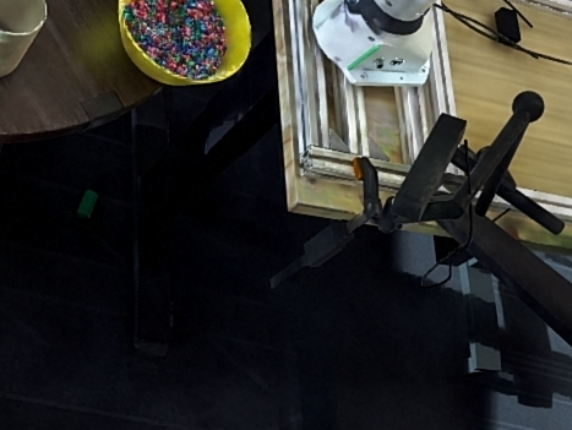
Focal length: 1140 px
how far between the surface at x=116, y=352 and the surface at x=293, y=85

approx 81 cm

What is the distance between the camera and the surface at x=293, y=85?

Close to 185 cm.

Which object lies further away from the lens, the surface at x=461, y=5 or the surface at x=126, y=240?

My answer is the surface at x=126, y=240.

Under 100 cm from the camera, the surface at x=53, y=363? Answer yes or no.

No

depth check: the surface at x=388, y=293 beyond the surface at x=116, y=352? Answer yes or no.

Yes

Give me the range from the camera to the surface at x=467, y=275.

279 cm or so.

